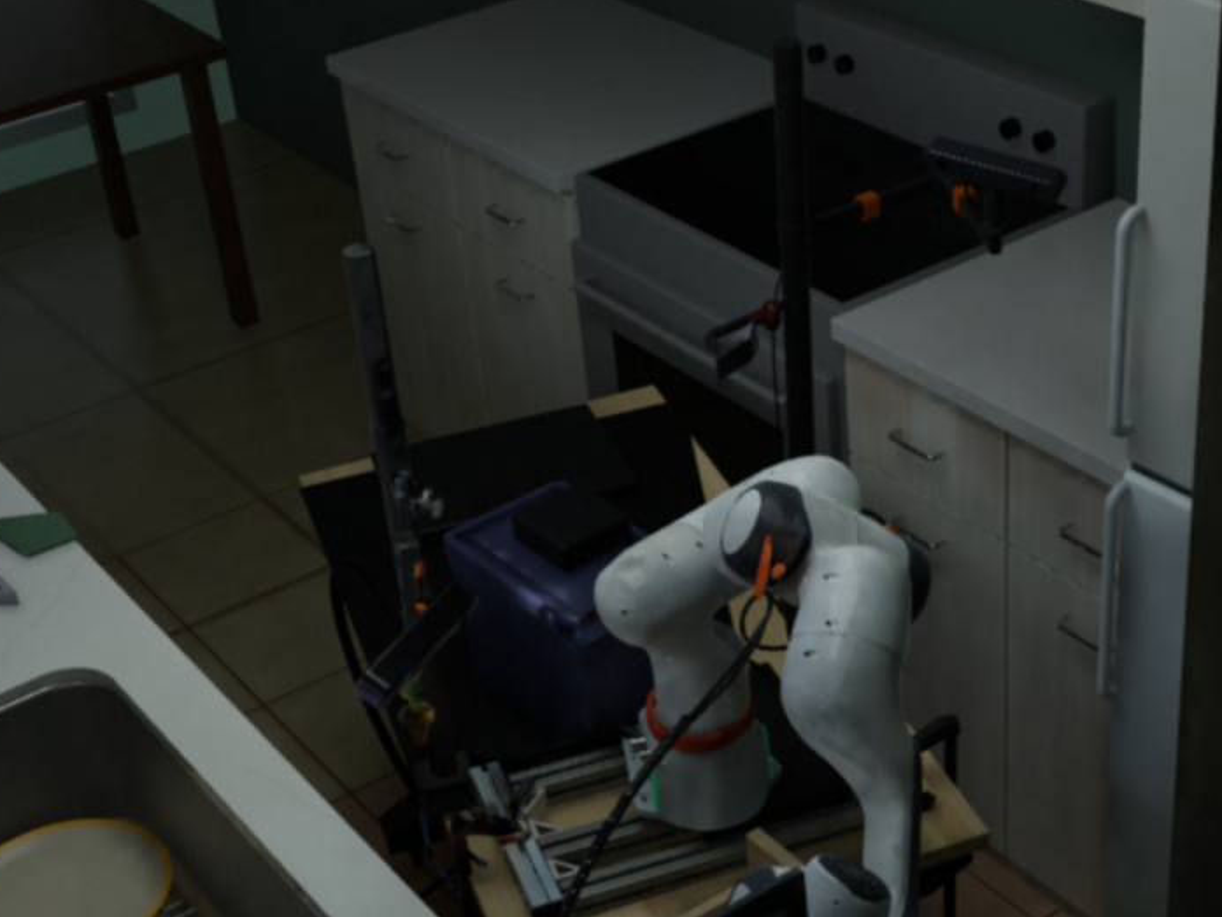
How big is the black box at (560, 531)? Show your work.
Real span: about 12.1 cm
Edge pixels: (528, 548), (613, 506)
Span in the image = sqrt((613 - 528)^2 + (548 - 506)^2) = 95 px
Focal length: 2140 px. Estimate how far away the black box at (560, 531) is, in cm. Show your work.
Distance = focal length * real span / span in the image = 2140 * 12.1 / 95 = 272.6 cm
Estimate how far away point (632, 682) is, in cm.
269.5
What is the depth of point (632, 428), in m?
3.432
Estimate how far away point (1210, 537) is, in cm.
120.2
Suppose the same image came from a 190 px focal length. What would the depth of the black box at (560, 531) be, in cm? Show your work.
Distance = focal length * real span / span in the image = 190 * 12.1 / 95 = 24.2 cm
